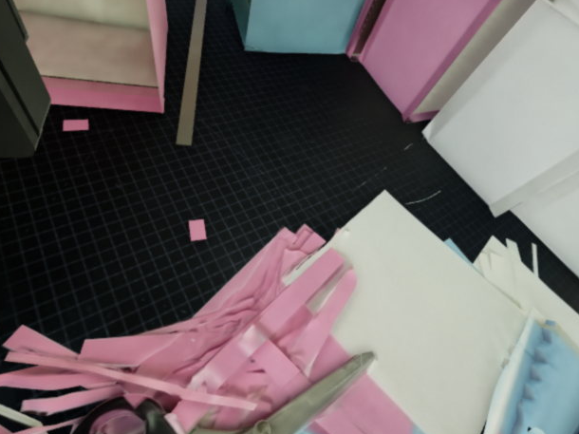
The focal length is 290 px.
The spot at pixel (0, 307) and the scissors located at (284, 428) are 0.19 meters apart.
The depth at the spot at pixel (289, 331) is 0.20 meters.
Along the camera's viewing axis, the spot at pixel (0, 307) is 0.18 meters out.
